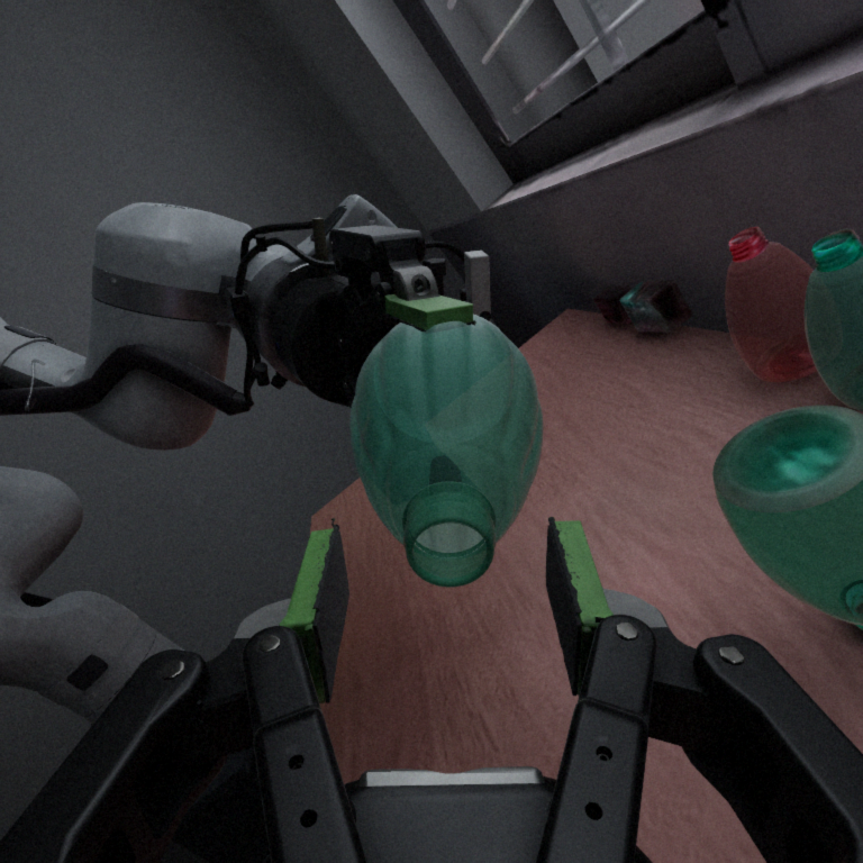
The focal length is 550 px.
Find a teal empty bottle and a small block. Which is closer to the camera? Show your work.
Teal empty bottle: pixel (480, 442), depth ≈ 17.3 cm
Small block: pixel (648, 301), depth ≈ 69.3 cm
Compare the depths: 17.3 < 69.3
Closer to the camera: teal empty bottle
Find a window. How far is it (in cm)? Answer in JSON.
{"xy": [709, 57], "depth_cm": 58.6}
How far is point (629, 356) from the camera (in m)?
0.73
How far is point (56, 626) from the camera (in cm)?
56.9
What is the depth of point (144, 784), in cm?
10.7
